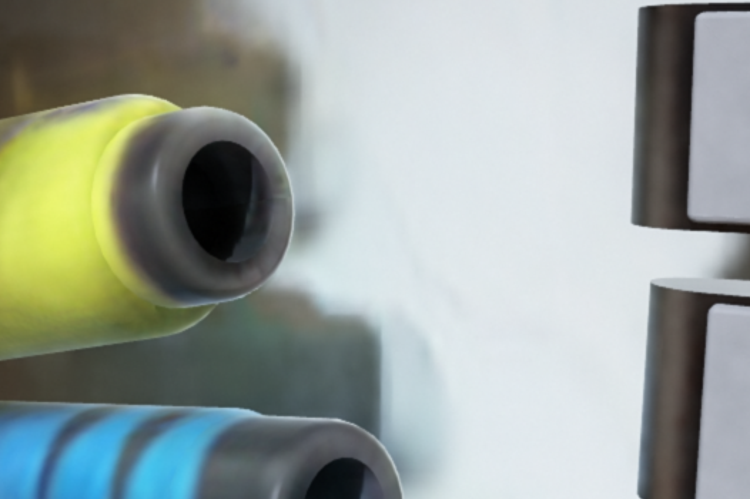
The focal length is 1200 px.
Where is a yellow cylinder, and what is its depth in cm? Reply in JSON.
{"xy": [177, 203], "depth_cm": 20.2}
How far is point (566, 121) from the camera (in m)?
0.235
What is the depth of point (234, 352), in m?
0.301
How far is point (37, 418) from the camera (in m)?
0.243
